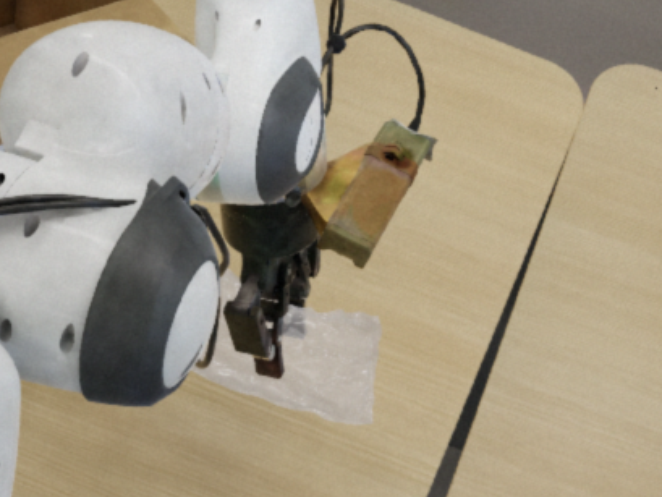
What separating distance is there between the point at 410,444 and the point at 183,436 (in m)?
0.19

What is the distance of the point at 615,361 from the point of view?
2088 mm

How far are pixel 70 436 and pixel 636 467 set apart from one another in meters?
0.48

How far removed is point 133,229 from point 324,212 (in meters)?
0.51

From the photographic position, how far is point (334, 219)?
1.67m

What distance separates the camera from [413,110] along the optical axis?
2.22 metres

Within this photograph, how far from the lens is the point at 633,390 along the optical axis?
6.800 ft

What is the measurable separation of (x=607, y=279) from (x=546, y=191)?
10.7cm

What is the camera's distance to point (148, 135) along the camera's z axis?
1245 millimetres

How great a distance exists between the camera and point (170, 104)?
4.137 feet

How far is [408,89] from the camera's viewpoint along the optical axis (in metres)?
2.23

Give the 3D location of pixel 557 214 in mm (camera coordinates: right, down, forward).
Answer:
(210, -31, 2172)

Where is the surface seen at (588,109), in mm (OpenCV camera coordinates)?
(247, -134, 2250)

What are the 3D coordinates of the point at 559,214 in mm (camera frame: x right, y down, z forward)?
(211, -31, 2172)

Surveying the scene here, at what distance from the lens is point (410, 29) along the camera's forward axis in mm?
2274

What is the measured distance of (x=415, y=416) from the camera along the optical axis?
6.642 ft
